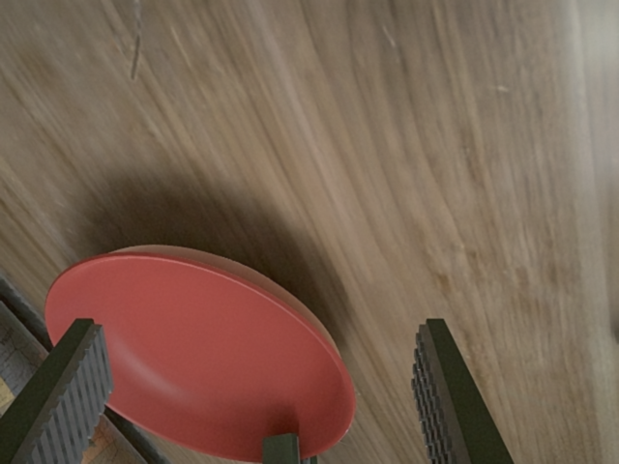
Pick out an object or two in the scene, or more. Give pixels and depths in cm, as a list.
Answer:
- red plate (168, 332): 33.8 cm

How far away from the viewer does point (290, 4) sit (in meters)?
0.217

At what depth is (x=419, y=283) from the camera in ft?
0.959

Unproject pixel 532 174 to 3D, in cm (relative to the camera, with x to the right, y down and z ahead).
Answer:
(9.0, -2.3, 23.7)

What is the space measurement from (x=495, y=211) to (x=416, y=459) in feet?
0.723

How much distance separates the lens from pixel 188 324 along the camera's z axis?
0.328 meters

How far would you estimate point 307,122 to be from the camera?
0.815 feet

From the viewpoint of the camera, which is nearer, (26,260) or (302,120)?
(302,120)

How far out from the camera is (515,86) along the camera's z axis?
8.49 inches

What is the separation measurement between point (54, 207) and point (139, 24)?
0.134m

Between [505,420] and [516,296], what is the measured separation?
0.105 meters

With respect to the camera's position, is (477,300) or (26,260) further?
(26,260)

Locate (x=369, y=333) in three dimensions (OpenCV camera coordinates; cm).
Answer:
(3.4, 5.7, 32.7)

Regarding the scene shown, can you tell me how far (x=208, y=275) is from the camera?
0.971ft

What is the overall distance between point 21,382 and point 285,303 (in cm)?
22.0

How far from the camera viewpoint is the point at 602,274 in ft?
0.853

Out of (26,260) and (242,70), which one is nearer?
(242,70)

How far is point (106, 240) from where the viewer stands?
33.3 centimetres
